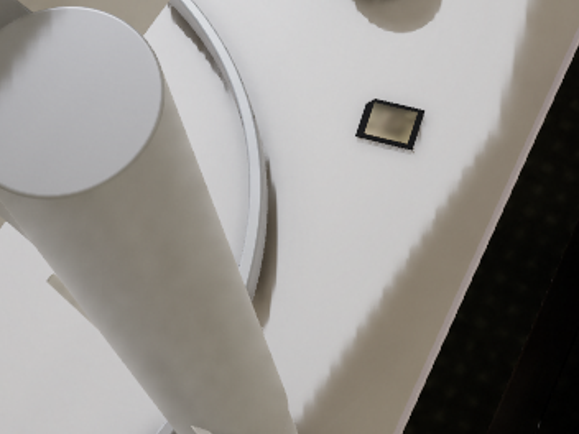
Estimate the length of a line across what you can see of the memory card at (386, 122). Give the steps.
Actual size ≈ 3.2 cm
Edge pixels: (361, 116), (419, 130)
Size in pixels = √((419 − 361)² + (130 − 116)²) = 60 px
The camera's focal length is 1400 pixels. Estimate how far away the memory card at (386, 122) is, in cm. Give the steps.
Distance from the camera = focal length × actual size ÷ size in pixels = 1400 × 3.2 ÷ 60 = 74.7 cm
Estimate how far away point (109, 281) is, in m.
0.353
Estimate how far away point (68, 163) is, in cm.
30.3
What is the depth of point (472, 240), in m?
0.735
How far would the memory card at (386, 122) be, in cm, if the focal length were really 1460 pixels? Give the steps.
Distance from the camera = focal length × actual size ÷ size in pixels = 1460 × 3.2 ÷ 60 = 77.9 cm
